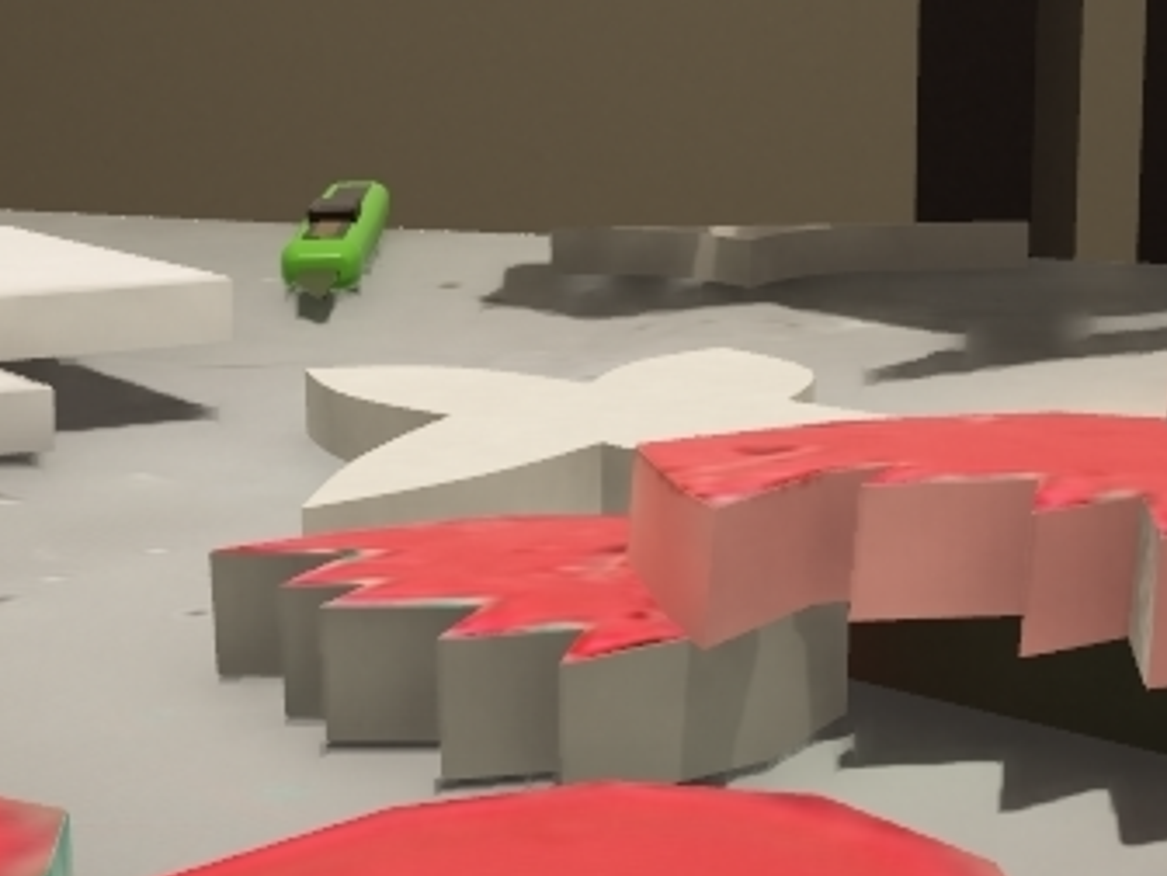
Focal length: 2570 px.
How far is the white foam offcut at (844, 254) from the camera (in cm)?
50.3
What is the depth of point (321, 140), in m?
2.15
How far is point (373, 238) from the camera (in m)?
0.54
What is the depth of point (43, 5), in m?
2.22
